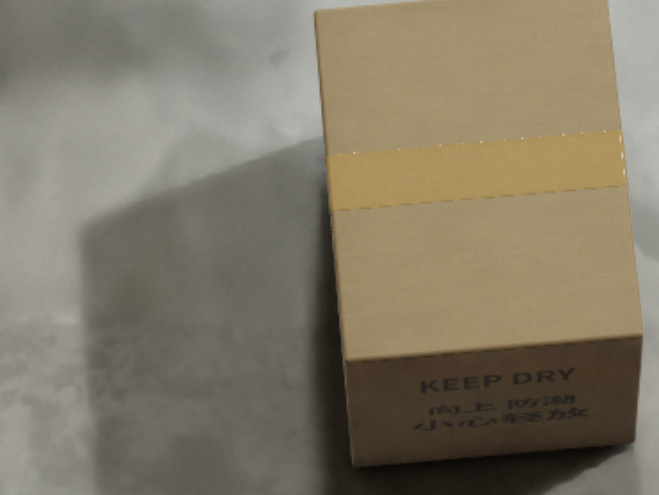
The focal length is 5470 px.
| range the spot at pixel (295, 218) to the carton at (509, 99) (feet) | 1.1 |
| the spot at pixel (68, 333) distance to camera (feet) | 14.9 |
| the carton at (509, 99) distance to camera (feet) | 14.2 |
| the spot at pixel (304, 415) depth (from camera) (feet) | 14.8 |
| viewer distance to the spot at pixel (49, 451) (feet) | 14.8 |
